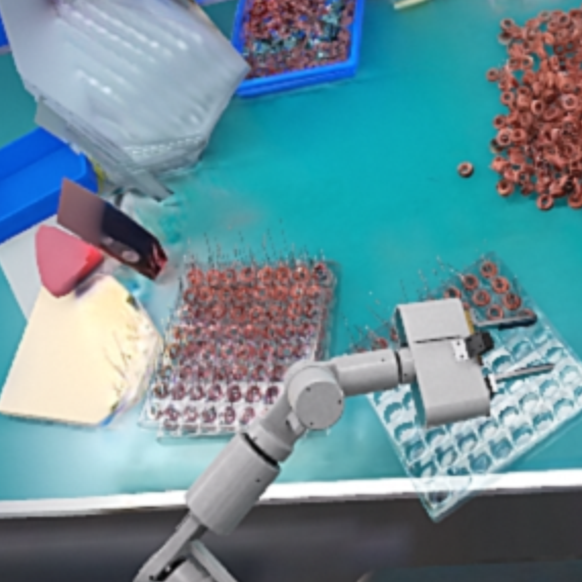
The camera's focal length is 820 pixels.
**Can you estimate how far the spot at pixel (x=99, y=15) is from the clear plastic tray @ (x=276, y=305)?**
roughly 0.84m

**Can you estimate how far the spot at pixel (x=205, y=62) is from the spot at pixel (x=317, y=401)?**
roughly 0.80m

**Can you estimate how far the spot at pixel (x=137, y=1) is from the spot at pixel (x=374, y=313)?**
roughly 0.91m

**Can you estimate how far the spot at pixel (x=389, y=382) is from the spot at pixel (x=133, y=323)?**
roughly 0.57m

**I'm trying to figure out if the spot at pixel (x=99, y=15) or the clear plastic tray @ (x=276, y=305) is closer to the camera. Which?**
the clear plastic tray @ (x=276, y=305)

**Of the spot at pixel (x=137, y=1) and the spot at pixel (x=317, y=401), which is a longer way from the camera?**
the spot at pixel (x=137, y=1)

